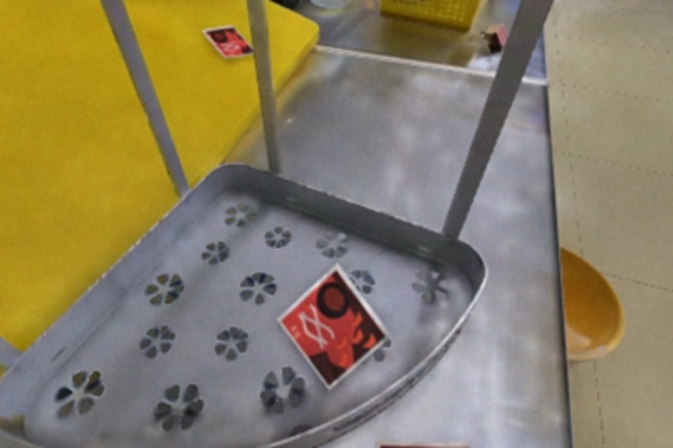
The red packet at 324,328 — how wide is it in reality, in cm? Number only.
5.6
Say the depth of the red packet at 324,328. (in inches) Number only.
10.2
